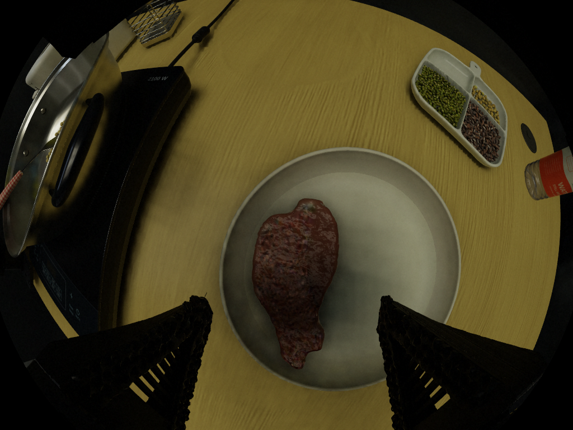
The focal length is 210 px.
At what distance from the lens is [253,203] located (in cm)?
16.6

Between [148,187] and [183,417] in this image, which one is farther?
[148,187]

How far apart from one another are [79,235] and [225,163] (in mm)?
190

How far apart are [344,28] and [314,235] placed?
309 millimetres

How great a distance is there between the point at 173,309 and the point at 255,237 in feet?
0.369

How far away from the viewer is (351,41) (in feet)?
0.693

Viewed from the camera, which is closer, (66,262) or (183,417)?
(183,417)

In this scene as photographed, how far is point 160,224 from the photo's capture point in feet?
0.642

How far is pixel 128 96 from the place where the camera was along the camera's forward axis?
165 mm

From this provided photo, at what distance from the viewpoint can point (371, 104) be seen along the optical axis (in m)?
0.196

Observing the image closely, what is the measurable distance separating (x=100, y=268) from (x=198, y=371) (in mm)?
152

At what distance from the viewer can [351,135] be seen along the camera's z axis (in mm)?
193

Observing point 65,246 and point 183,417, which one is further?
point 65,246

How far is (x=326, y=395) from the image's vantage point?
16.0cm

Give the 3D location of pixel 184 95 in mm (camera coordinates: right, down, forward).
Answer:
(-113, -133, 186)

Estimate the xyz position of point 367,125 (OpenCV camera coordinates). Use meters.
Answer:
(0.085, -0.094, 0.193)

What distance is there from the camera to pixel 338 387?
13.5 cm
